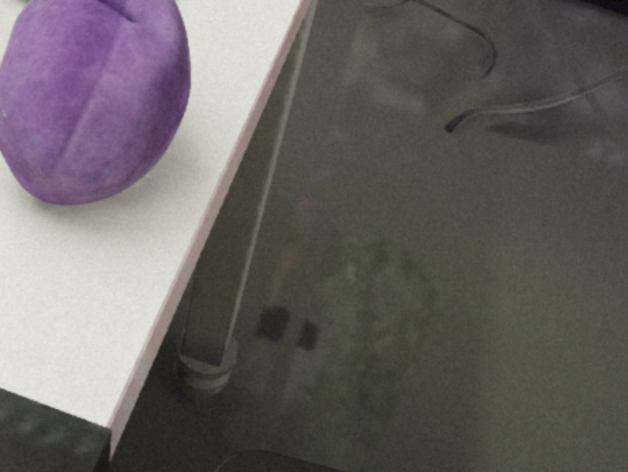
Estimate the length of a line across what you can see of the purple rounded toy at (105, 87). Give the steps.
Real size ≈ 5.9 cm
Edges: (4, 54), (183, 114)
Size in the image = √((183 - 4)² + (114 - 54)²) = 189 px
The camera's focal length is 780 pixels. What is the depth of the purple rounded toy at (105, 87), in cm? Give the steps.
Depth = focal length × real size / size in the image = 780 × 5.9 / 189 = 24.3 cm
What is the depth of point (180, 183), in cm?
28.6
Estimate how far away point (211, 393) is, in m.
1.060
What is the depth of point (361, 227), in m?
1.381
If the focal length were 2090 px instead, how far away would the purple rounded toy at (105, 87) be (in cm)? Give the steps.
Depth = focal length × real size / size in the image = 2090 × 5.9 / 189 = 65.2 cm
